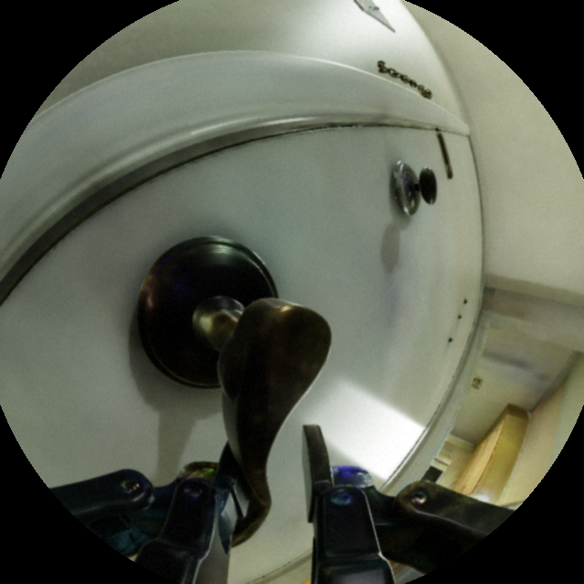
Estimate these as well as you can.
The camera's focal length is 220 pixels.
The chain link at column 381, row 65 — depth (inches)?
The camera is 4.5 inches from the chain link at column 381, row 65.
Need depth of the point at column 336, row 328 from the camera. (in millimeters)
Close to 142 millimeters.
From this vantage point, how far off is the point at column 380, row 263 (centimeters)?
It's roughly 16.1 centimeters from the lens.
